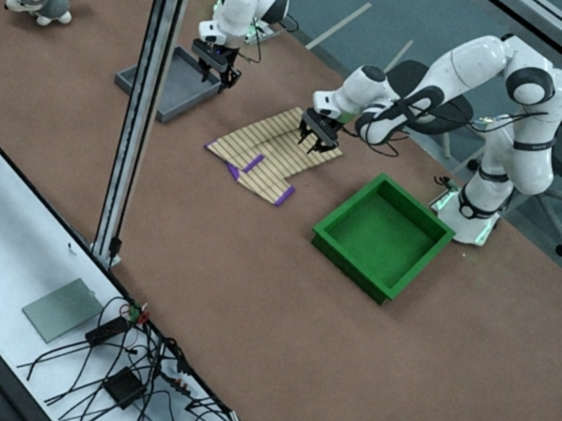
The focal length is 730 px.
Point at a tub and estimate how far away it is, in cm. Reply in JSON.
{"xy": [375, 244], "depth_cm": 213.9}
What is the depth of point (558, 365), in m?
2.050
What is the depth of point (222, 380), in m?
1.718
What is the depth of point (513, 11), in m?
0.851
